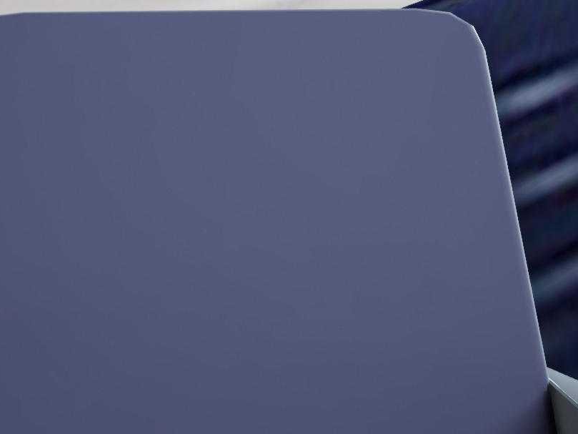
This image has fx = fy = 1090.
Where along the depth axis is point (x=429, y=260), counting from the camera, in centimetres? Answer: 12.9 centimetres
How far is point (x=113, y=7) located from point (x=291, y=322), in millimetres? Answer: 145 millimetres
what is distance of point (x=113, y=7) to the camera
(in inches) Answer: 9.8 inches
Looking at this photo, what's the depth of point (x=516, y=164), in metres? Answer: 0.187 metres
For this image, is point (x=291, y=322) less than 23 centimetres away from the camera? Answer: yes
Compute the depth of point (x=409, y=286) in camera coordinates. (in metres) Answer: 0.127 metres
